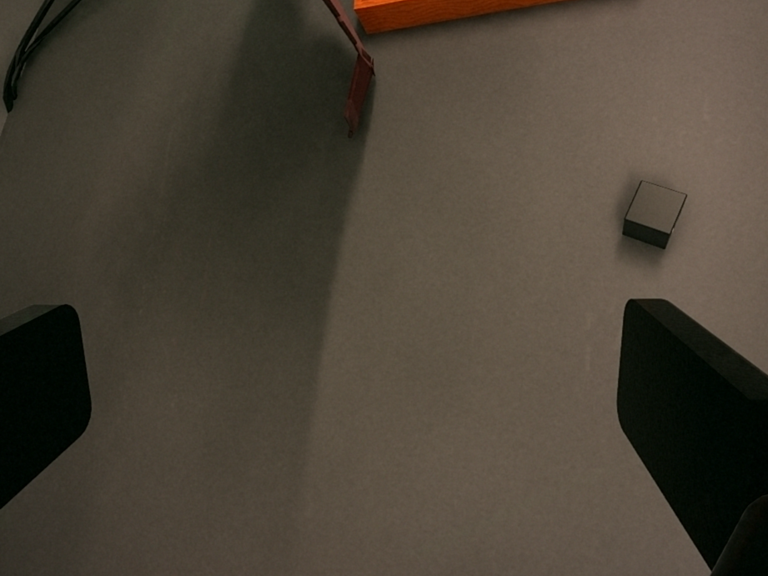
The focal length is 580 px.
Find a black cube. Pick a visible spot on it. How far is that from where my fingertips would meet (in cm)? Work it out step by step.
Where the fingertips would meet: at (361, 332), depth ≈ 10.7 cm
Black cube: at (656, 215), depth ≈ 45.0 cm
Forward = object depth - fingertip depth = 45.0 - 10.7 = 34.3 cm
Right of the fingertips ≈ 19.1 cm
Down from the fingertips ≈ -4.6 cm
Straight-line distance = √(forward² + right² + down²) = √(34.3² + 19.1² + (-4.6)²) = 39.5 cm
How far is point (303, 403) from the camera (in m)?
0.520
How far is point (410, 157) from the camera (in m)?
0.569
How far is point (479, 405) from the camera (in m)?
0.478
